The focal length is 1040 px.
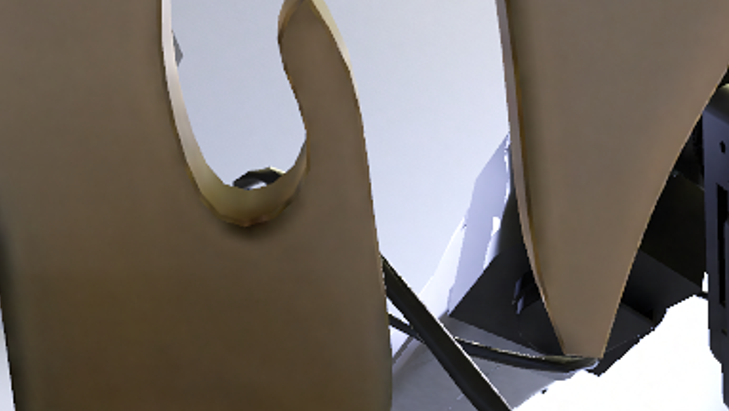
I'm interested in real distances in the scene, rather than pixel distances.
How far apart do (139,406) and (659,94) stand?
45 millimetres

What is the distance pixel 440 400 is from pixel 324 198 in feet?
1.196

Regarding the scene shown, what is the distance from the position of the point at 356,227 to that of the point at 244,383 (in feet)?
0.053

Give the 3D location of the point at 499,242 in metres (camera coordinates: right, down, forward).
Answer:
(0.043, 0.012, 0.337)

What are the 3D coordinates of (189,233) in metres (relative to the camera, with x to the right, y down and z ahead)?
(-0.013, 0.002, 0.074)

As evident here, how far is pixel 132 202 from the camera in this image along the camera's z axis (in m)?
0.072

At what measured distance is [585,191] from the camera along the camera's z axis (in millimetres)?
74

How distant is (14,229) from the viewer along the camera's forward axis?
2.86 inches

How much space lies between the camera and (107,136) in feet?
0.229

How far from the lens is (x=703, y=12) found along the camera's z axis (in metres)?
0.068

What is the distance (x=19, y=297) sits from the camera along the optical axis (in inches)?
2.97

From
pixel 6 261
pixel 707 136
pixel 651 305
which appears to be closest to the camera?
pixel 6 261

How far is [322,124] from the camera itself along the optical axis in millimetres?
70

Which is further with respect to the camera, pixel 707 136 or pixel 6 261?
pixel 707 136

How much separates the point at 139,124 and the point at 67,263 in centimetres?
1.3

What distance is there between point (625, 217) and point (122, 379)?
1.54 inches

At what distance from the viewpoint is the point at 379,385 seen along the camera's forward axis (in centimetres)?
8.1

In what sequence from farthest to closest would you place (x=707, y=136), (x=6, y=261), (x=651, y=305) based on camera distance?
1. (x=651, y=305)
2. (x=707, y=136)
3. (x=6, y=261)

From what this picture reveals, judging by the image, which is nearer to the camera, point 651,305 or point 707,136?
point 707,136

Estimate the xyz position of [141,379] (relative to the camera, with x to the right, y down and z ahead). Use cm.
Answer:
(-1.7, 1.4, 7.9)

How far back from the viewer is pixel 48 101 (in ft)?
0.224
